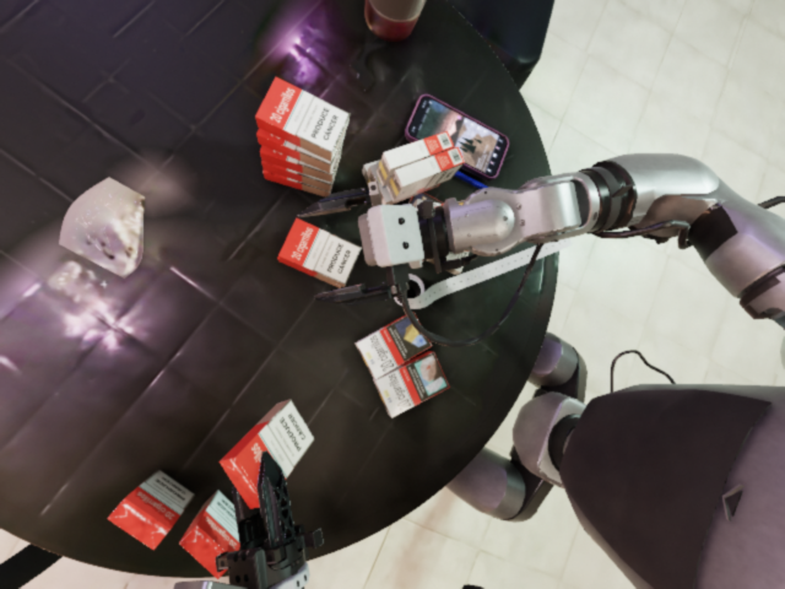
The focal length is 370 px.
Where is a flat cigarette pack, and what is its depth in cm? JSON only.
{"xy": [379, 355], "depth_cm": 50.6}
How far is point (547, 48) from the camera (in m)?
1.552
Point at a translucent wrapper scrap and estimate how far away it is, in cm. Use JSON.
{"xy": [99, 231], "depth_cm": 46.5}
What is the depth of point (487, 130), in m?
0.591
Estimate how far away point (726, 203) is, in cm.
33.7
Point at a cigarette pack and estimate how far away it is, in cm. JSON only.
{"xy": [280, 115], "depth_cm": 42.0}
